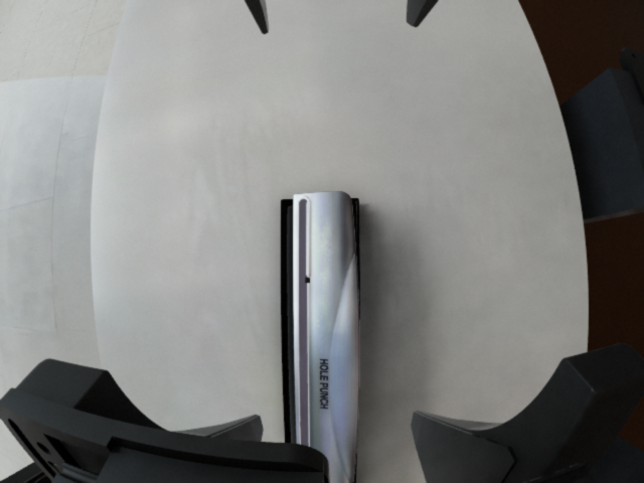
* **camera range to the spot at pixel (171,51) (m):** 0.273
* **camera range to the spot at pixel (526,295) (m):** 0.238
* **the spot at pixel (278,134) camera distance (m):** 0.259
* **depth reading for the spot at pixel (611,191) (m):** 0.249
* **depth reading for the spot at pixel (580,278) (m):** 0.235
